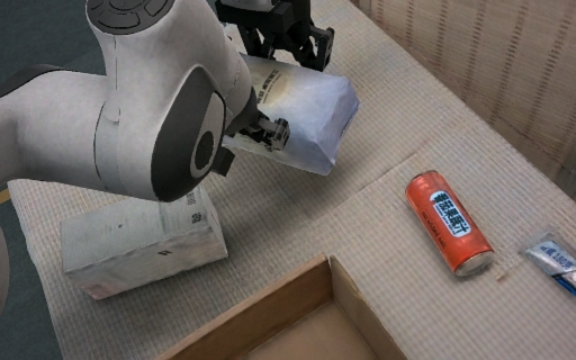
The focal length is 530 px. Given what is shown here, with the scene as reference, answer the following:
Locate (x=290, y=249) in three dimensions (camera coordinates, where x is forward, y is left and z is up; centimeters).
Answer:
(77.2, -0.4, -10.1)

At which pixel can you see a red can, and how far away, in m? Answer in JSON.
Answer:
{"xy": [443, 209], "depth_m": 0.705}

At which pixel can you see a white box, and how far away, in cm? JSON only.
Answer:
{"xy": [89, 246], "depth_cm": 70.5}

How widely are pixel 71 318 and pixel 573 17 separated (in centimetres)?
88.3

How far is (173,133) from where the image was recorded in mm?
391

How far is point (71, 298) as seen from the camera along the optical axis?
779mm

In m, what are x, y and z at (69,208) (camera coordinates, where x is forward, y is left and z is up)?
(0.869, 0.360, -0.047)

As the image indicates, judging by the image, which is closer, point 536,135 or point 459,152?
point 459,152

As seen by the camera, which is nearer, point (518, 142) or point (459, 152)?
point (459, 152)

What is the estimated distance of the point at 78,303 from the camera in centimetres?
77.4

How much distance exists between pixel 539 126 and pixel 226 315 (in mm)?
752

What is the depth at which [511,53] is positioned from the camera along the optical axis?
0.941 meters

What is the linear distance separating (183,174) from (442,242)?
0.415 meters

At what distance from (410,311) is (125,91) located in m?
0.483

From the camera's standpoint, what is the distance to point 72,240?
71.4 centimetres

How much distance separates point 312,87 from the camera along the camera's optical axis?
0.701 m

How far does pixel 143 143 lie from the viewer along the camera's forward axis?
0.386 m

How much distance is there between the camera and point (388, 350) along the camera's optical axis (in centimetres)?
60.2

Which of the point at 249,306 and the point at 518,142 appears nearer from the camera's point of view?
the point at 249,306
